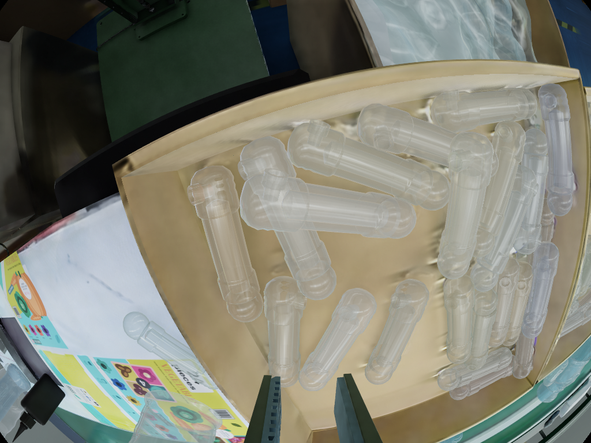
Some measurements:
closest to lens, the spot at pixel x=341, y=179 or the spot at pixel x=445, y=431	The spot at pixel x=341, y=179
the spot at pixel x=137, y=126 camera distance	58 cm
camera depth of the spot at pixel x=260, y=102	8 cm
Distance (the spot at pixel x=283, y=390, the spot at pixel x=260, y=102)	22 cm
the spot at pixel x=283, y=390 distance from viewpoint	19 cm
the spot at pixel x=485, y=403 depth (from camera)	16 cm
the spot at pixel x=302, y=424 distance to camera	20 cm
